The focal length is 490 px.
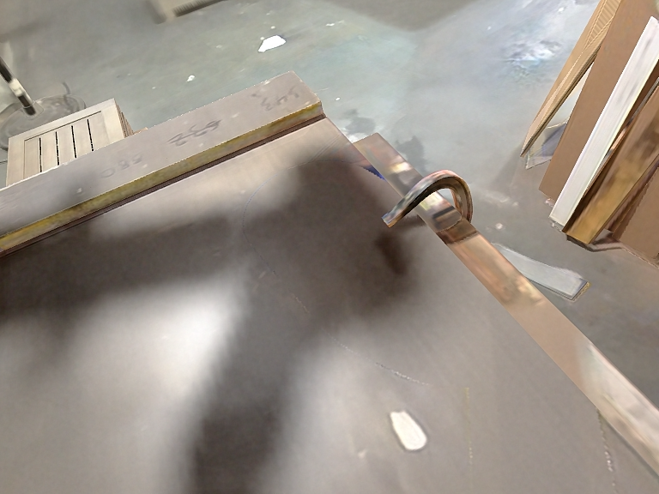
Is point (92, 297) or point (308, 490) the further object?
point (92, 297)

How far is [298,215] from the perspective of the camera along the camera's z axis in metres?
0.48

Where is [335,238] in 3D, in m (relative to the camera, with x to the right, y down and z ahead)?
(0.006, -0.007, 0.449)

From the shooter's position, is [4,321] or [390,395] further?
[4,321]

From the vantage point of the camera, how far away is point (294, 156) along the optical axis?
54.2 centimetres

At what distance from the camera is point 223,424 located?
0.35 m

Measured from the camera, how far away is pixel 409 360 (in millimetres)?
356

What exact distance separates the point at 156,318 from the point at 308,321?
0.14 metres

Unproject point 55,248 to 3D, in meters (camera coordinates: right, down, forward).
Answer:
(-0.287, 0.001, 0.513)

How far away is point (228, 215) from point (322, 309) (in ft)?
0.52

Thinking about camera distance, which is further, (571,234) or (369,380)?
(571,234)

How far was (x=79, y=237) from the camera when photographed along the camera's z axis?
0.52m

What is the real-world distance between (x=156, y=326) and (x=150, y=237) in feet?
0.38

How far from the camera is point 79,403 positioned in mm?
383

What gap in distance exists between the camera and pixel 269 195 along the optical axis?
0.51 m

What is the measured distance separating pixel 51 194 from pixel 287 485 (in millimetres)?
428

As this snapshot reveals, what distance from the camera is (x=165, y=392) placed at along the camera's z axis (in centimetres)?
37.6

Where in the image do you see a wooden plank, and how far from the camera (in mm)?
(616, 184), 1255 mm

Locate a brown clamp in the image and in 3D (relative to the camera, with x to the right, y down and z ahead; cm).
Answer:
(394, 215), at (5.8, -2.8, 43.9)
